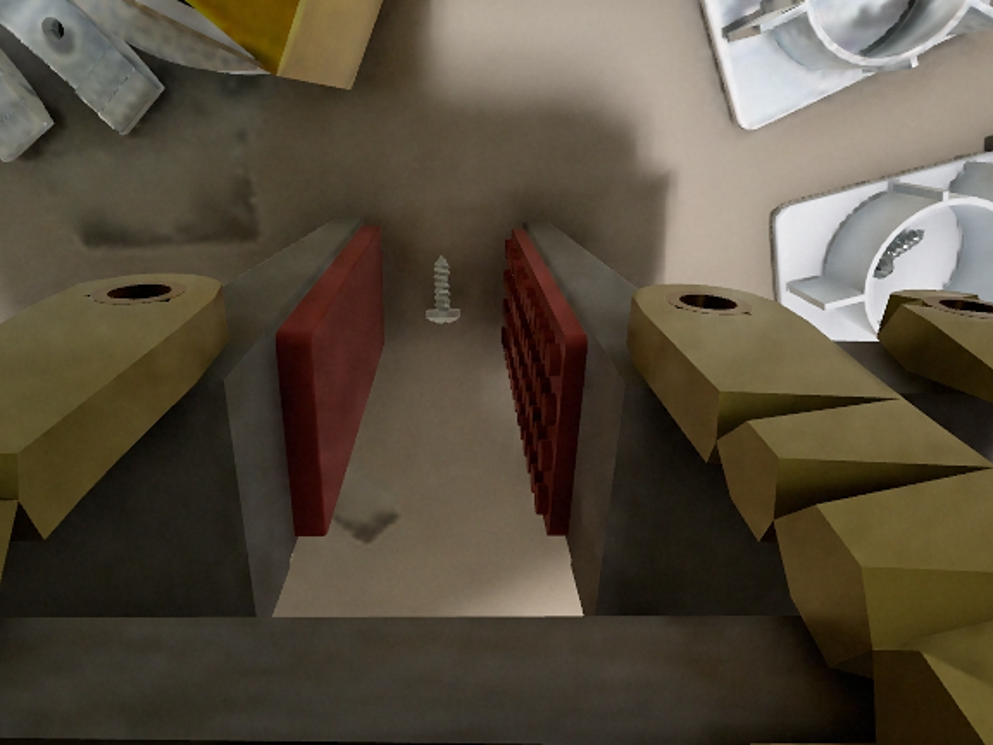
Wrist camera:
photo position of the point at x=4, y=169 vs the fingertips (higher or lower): higher
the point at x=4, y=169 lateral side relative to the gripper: left
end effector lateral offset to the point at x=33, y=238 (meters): left 0.069
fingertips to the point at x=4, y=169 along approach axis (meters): 0.005
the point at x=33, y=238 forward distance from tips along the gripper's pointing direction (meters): 0.005
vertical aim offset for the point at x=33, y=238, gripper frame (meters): up 0.009
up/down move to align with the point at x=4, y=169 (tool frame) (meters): up 0.020
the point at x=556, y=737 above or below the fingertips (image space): below
